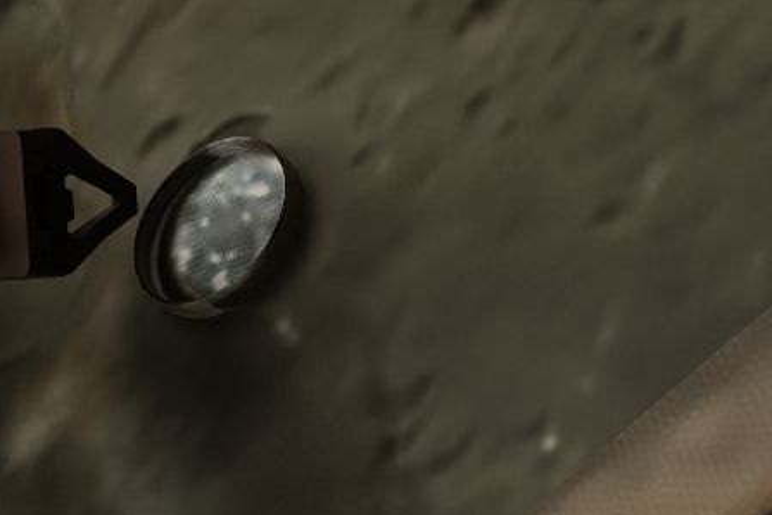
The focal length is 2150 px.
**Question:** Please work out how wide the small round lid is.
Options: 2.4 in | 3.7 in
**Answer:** 3.7 in

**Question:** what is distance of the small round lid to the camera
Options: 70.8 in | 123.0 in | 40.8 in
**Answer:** 40.8 in

